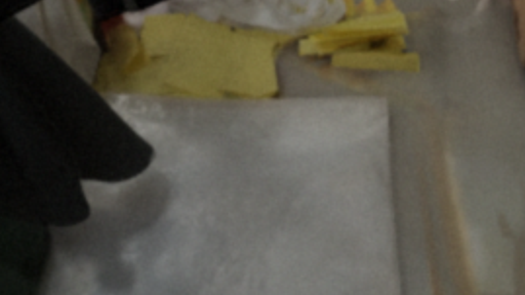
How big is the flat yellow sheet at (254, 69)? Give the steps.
Physical span ≈ 7.3 cm
Endpoints: (219, 60), (275, 75)
Span in pixels = √((275 - 219)² + (75 - 60)²) = 58 px
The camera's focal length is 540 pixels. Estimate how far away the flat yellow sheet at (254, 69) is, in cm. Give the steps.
Depth = focal length × physical span / span in pixels = 540 × 7.3 / 58 = 68.0 cm
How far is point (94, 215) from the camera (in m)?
0.555
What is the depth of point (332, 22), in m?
0.701
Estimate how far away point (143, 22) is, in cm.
70.1
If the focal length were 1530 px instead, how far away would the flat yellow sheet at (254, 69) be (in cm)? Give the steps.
Depth = focal length × physical span / span in pixels = 1530 × 7.3 / 58 = 192.6 cm
